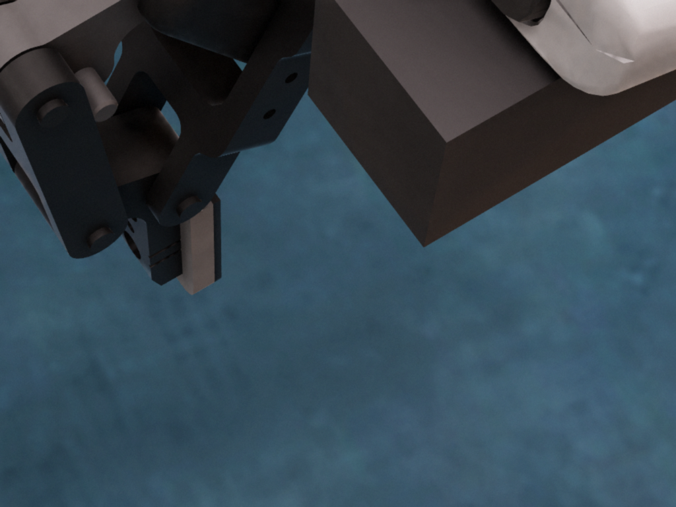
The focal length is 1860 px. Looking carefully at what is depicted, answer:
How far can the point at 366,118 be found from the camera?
0.216 m

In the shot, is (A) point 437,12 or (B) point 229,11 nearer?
(A) point 437,12

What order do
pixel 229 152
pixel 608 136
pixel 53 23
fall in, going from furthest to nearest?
1. pixel 229 152
2. pixel 53 23
3. pixel 608 136

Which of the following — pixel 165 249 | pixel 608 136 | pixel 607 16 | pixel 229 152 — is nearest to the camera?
pixel 607 16

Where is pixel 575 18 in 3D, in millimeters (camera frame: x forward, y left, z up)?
(190, -24, 24)

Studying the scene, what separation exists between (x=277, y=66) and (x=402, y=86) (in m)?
0.101

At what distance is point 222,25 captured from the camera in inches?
11.49

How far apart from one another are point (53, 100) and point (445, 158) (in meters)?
0.093

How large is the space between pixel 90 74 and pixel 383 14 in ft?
0.313

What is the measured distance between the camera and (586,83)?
195 mm

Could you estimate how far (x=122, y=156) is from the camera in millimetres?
328

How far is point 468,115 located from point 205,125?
0.397ft

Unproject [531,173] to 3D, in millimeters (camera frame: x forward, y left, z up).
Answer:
(223, -23, 10)

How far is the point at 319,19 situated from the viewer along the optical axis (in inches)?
8.39

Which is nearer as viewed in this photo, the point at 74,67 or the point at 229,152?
the point at 74,67

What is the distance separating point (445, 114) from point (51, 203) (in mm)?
119

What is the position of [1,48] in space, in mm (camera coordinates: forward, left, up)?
(277, 50, 31)

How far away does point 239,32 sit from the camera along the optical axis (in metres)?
0.297

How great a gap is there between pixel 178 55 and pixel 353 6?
11.7 cm

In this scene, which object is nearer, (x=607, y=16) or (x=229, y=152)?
(x=607, y=16)

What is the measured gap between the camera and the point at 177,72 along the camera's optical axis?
0.318 meters

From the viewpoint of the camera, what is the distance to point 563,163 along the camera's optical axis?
227 mm

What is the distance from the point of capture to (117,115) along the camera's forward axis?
334 mm
